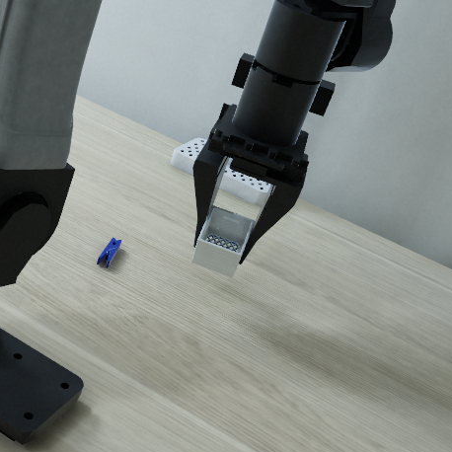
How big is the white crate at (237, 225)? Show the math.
True size ≈ 5.4 cm
Edge pixels: (211, 270), (233, 212)
Size in pixels = √((233 − 211)² + (270 − 212)²) = 62 px
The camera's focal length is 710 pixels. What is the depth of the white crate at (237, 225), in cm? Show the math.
Depth = focal length × true size ÷ size in pixels = 710 × 5.4 ÷ 62 = 61.8 cm
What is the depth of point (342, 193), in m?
0.90
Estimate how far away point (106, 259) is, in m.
0.65
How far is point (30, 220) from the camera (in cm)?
42.2
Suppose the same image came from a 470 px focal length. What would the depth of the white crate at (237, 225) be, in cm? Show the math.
Depth = focal length × true size ÷ size in pixels = 470 × 5.4 ÷ 62 = 40.9 cm
